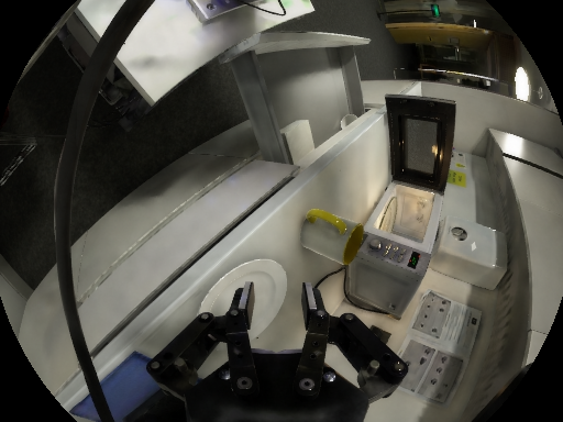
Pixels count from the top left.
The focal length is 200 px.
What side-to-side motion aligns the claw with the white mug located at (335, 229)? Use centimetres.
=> Looks like 9.6 centimetres right.
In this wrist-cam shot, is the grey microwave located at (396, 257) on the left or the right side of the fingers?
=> For the grey microwave located at (396, 257), it's right.
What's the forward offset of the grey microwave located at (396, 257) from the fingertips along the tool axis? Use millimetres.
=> Estimated 283 millimetres.
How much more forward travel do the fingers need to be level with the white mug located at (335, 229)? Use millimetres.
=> It's 179 millimetres.
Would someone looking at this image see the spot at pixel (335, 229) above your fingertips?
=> Yes.
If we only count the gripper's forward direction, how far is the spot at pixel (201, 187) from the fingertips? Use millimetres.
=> Approximately 344 millimetres.
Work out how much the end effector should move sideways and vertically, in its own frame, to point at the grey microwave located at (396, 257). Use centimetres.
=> It's 30.7 centimetres right and 12.3 centimetres down.
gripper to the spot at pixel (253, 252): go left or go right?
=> Left, judging by the image.
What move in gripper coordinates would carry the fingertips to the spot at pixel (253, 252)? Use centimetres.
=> Go 4.1 centimetres left, 2.7 centimetres down and 13.8 centimetres forward.
